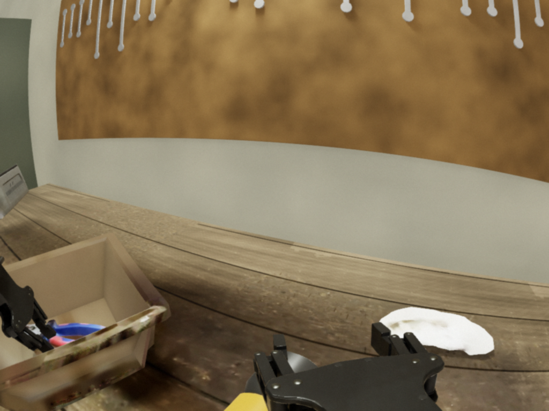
pixel <400, 334> position wrt fingertips - 0.178 metres to the right, 0.109 metres down, 0.218 metres forward
required TCP move to reach pixel <79, 378> - 0.323 metres to the left, 0.157 metres down, 0.133 metres forward
hand lateral shift for pixel <66, 374> - 0.325 metres to the left
